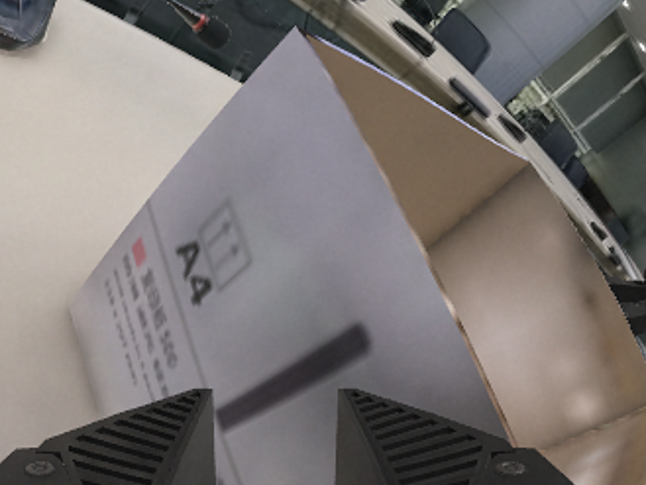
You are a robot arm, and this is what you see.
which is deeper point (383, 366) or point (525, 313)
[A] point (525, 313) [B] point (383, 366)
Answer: [A] point (525, 313)
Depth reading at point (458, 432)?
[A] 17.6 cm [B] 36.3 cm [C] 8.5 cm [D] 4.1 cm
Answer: [C] 8.5 cm
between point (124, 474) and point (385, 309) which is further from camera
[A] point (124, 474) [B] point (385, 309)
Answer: [B] point (385, 309)
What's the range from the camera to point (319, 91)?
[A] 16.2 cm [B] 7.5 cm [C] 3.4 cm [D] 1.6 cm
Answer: [A] 16.2 cm
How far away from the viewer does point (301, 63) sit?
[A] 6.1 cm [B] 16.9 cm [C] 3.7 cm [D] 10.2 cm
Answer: [B] 16.9 cm
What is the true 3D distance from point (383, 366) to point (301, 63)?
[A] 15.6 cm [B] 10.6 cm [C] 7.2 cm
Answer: [B] 10.6 cm
